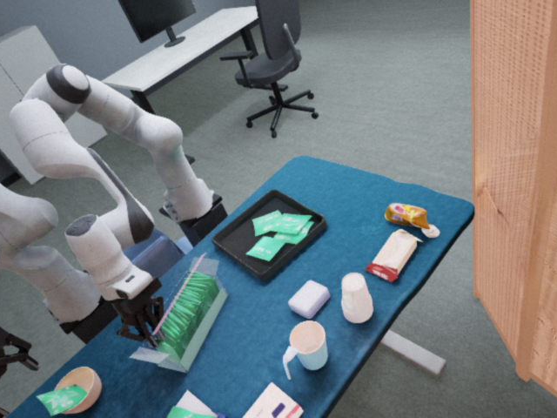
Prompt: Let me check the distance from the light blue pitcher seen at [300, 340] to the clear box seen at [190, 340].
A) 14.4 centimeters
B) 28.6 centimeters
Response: B

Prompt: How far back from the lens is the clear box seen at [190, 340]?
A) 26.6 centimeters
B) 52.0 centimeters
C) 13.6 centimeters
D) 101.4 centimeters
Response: D

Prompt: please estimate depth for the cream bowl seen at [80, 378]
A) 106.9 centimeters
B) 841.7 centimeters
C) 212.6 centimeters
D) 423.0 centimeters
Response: A

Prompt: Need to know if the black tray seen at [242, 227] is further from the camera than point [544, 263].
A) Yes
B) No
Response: A

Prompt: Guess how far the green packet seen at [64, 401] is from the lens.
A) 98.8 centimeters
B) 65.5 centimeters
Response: A

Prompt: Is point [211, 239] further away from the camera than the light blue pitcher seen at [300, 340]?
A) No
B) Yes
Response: B

